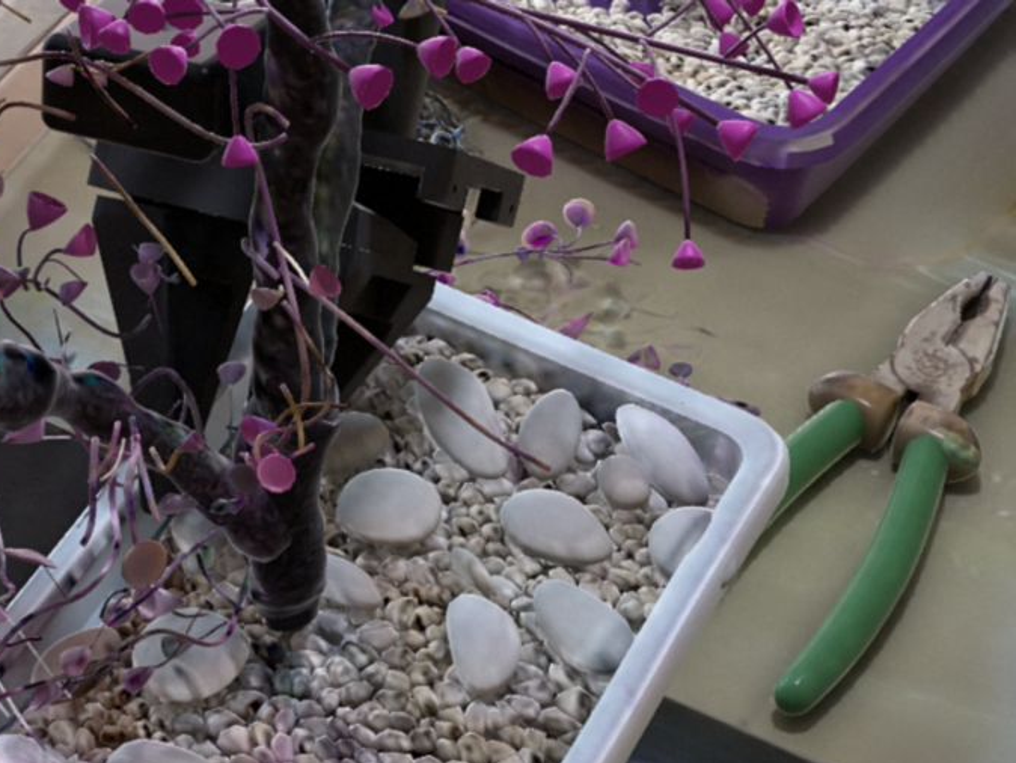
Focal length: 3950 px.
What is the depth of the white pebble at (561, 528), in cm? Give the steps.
True span ≈ 2.7 cm
Edges: (500, 516), (608, 537)
Span in pixels = √((608 − 500)² + (537 − 516)²) = 110 px
Distance = focal length × true span / span in pixels = 3950 × 2.7 / 110 = 97.0 cm
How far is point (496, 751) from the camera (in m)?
0.93
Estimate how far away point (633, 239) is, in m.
1.18
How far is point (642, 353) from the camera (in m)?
1.17
